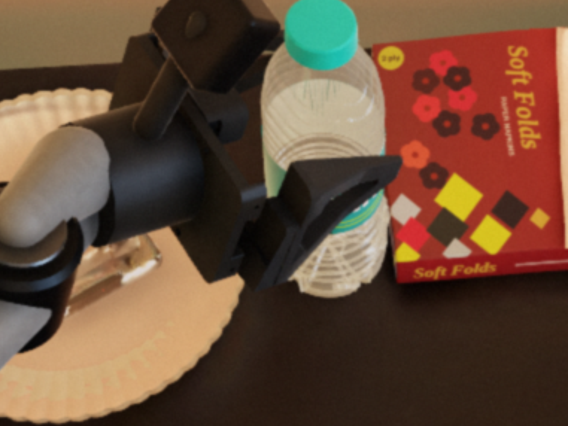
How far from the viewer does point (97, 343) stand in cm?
105.1

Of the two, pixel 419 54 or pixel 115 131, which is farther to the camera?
pixel 419 54

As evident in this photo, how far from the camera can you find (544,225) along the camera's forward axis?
42.38 inches

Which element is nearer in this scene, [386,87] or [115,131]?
[115,131]

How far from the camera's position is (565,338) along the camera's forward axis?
3.498 ft

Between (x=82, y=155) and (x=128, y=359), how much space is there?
0.186 metres

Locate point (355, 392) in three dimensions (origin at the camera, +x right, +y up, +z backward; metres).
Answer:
(0.036, -0.090, -1.055)

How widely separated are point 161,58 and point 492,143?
0.237 m

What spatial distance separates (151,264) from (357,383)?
0.120 meters

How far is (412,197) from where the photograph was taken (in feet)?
3.567

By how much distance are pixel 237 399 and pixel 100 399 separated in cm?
7.5

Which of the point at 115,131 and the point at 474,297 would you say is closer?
the point at 115,131

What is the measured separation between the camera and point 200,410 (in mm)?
1053

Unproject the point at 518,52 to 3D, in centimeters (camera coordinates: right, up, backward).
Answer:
(12.5, 8.6, -112.5)

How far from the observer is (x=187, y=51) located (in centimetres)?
86.8

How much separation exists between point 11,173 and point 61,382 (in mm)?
133

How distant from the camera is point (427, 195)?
108.7cm

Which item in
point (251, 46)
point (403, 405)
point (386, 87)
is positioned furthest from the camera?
point (386, 87)

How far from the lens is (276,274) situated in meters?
0.942

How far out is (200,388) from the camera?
1059 mm

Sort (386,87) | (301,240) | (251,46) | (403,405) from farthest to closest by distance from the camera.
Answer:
(386,87), (403,405), (301,240), (251,46)

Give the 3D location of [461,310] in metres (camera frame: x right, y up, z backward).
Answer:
(0.091, -0.050, -1.076)

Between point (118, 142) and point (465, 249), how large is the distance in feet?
0.796
